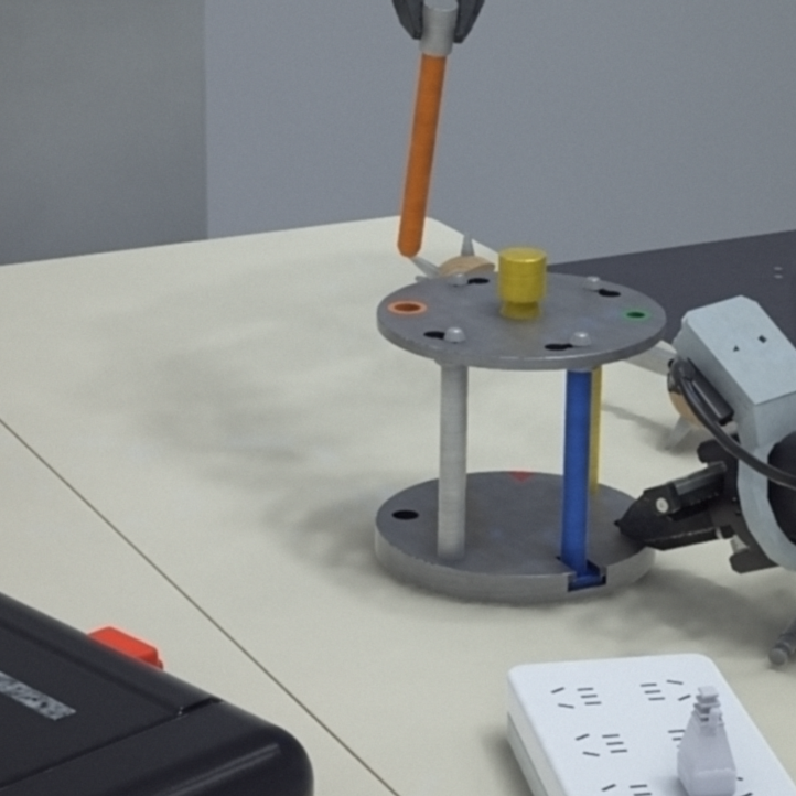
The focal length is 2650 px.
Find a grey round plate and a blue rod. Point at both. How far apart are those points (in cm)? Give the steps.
Grey round plate: pixel (535, 304), depth ≈ 122.2 cm
Blue rod: pixel (574, 501), depth ≈ 120.3 cm
Offset across the image ≈ 9.2 cm
Depth offset = 122.2 − 120.3 = 1.9 cm
Distance = √(offset across the image² + depth offset²) = √(9.2² + 1.9²) = 9.4 cm
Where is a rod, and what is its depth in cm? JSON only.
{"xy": [432, 73], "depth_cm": 124.3}
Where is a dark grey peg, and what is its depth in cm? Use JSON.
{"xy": [791, 637], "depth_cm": 115.6}
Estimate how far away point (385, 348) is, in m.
1.55
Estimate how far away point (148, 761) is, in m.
0.92
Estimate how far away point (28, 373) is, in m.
1.50
